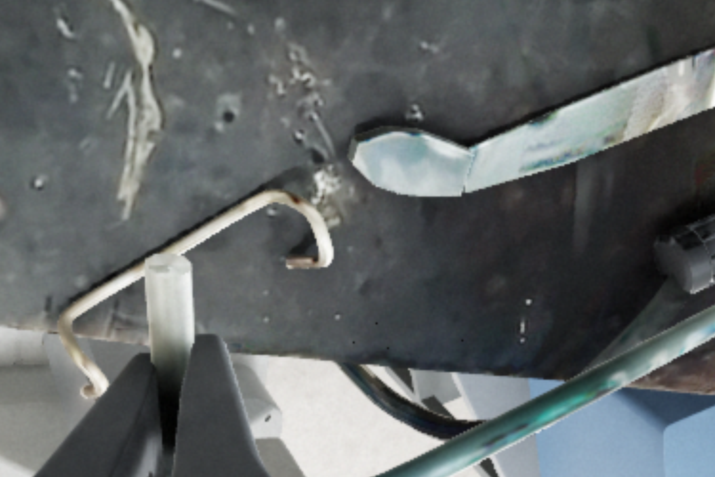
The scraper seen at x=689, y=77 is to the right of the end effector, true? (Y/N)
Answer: Y.
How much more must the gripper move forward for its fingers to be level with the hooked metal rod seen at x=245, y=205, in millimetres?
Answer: I'd say 182 mm.
